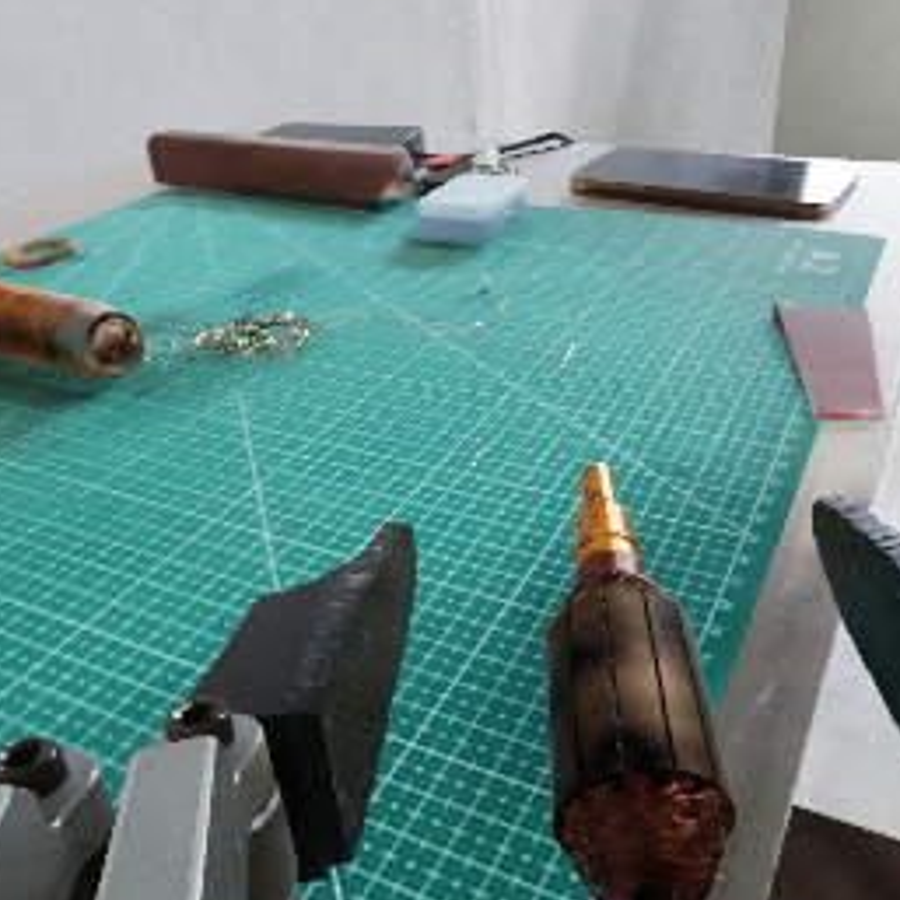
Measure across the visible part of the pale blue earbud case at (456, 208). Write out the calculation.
Actual size ≈ 6.1 cm
Edge pixels: (417, 208), (524, 208)
Apparent size = 524 - 417 = 107 px
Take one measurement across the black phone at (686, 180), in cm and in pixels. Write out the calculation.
Actual size ≈ 16.3 cm
Edge pixels: (570, 171), (850, 195)
Apparent size = sqrt((850 - 570)^2 + (195 - 171)^2) = 281 px
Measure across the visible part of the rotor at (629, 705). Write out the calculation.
Actual size ≈ 3.1 cm
Edge pixels: (547, 709), (710, 702)
Apparent size = sqrt((710 - 547)^2 + (709 - 702)^2) = 163 px
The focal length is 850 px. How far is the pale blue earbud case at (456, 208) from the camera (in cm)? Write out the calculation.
Depth = focal length * actual size / apparent size = 850 * 6.1 / 107 = 48.5 cm
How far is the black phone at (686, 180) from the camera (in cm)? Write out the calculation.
Depth = focal length * actual size / apparent size = 850 * 16.3 / 281 = 49.3 cm
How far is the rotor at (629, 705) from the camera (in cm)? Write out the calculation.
Depth = focal length * actual size / apparent size = 850 * 3.1 / 163 = 16.2 cm
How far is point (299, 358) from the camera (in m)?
0.346
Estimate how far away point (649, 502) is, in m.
0.254
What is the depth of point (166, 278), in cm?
43.0
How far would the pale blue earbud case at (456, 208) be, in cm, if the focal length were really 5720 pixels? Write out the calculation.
Depth = focal length * actual size / apparent size = 5720 * 6.1 / 107 = 326.1 cm
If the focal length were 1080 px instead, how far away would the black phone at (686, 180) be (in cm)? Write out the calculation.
Depth = focal length * actual size / apparent size = 1080 * 16.3 / 281 = 62.6 cm
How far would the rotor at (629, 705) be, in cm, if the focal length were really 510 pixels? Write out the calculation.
Depth = focal length * actual size / apparent size = 510 * 3.1 / 163 = 9.7 cm
